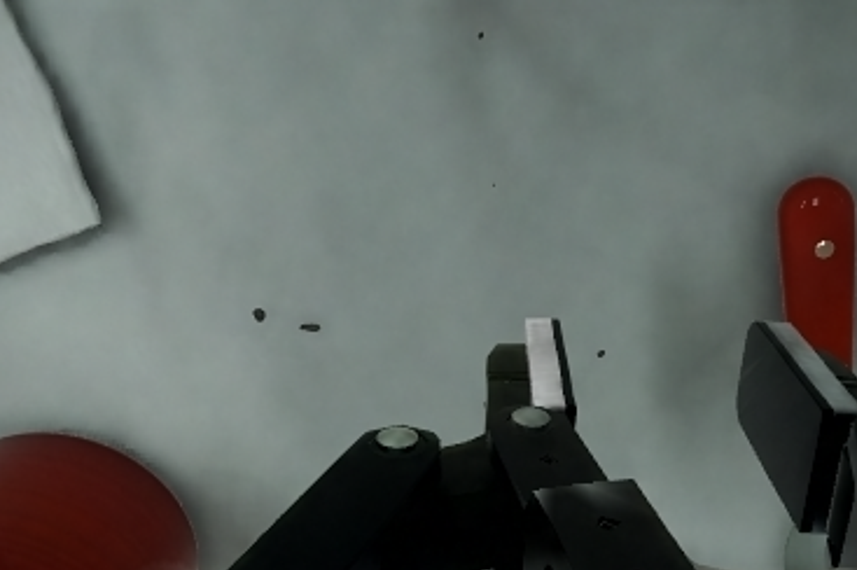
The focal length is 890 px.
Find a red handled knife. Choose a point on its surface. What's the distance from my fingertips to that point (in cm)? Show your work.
Where the fingertips would meet: at (648, 369), depth ≈ 16.9 cm
Red handled knife: at (823, 246), depth ≈ 21.5 cm
Ahead = object depth - fingertip depth = 21.5 - 16.9 = 4.6 cm
Right of the fingertips ≈ 5.2 cm
Down from the fingertips ≈ -2.8 cm
Straight-line distance = √(ahead² + right² + down²) = √(4.6² + 5.2² + (-2.8)²) = 7.5 cm
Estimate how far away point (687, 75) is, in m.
0.211
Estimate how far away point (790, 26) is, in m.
0.206
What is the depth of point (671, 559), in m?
0.089
